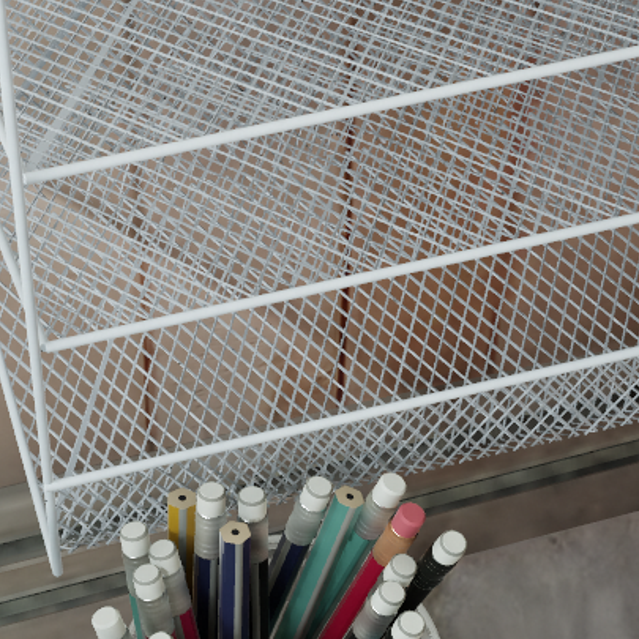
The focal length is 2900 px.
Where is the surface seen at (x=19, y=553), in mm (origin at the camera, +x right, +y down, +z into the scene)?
(-102, 80, 987)

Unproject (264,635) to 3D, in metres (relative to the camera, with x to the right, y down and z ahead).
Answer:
(-0.014, 0.081, 0.744)

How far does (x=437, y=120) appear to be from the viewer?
0.900 metres

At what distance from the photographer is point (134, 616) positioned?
731 millimetres

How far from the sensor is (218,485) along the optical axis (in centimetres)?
71.7

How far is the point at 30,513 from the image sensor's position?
0.986 m

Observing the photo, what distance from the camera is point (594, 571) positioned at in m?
0.915

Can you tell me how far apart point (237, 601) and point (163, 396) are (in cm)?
26.3

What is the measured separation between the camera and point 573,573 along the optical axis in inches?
36.00

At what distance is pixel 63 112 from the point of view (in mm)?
643

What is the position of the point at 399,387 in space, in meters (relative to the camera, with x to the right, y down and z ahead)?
(0.028, 0.024, 1.013)

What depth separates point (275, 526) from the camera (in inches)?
37.29

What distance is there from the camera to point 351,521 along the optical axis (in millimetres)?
728
